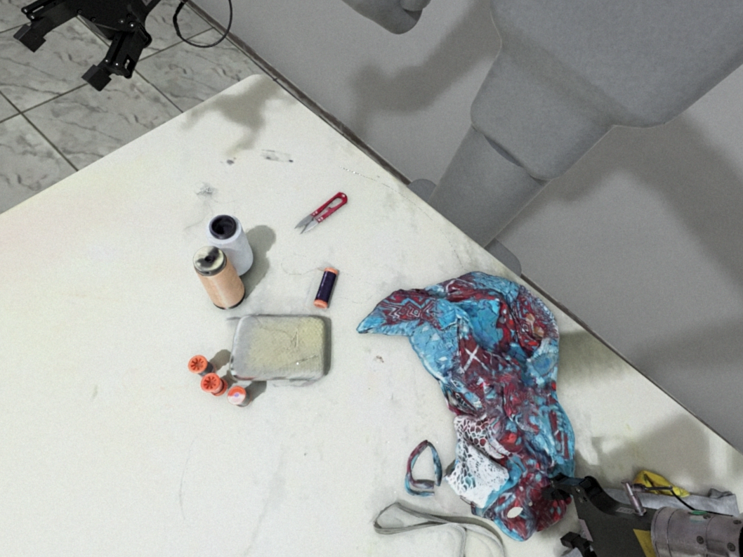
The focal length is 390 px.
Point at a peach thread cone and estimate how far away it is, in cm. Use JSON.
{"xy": [213, 278], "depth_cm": 44.1}
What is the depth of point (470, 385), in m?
0.532
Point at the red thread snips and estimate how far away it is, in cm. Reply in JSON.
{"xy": [303, 220], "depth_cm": 61.5}
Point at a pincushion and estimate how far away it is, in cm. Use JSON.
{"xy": [258, 355], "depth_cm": 48.1}
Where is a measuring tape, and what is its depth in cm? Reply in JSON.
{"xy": [403, 509], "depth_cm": 45.9}
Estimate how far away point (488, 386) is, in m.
0.532
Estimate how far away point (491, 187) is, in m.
0.646
